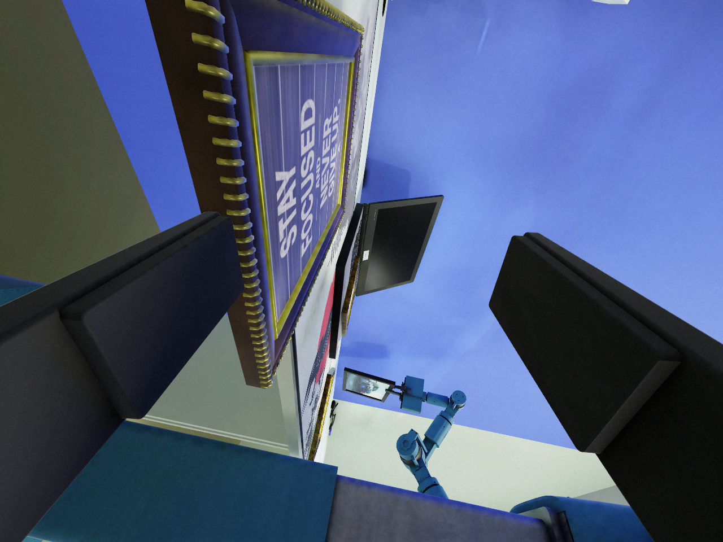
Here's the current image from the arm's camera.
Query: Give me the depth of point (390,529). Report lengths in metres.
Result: The depth is 0.389 metres.
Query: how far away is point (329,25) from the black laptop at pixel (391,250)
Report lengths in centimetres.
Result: That's roughly 66.9 centimetres.
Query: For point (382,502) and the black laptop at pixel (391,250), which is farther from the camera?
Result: The black laptop at pixel (391,250) is the more distant one.
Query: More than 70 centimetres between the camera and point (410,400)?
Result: yes
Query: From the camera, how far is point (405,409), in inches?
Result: The camera is 46.3 inches from point (405,409).
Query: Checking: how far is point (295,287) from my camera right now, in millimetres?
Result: Maybe 203 millimetres.
